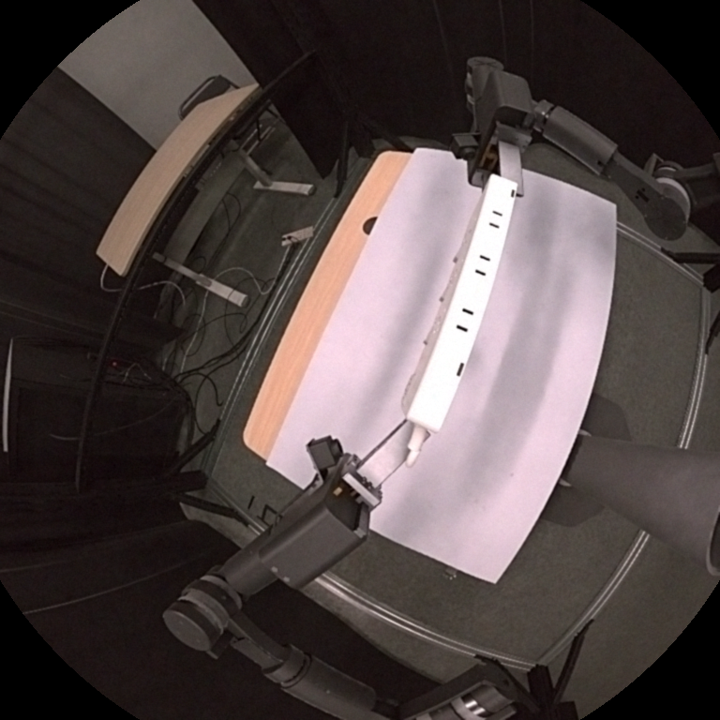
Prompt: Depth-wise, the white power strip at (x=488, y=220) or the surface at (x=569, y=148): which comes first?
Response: The white power strip at (x=488, y=220)

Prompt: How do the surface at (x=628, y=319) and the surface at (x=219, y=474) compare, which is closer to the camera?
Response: The surface at (x=628, y=319)

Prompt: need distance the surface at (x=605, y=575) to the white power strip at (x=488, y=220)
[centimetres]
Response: 148.8 centimeters

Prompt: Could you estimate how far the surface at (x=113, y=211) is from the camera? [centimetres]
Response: 109.7 centimeters

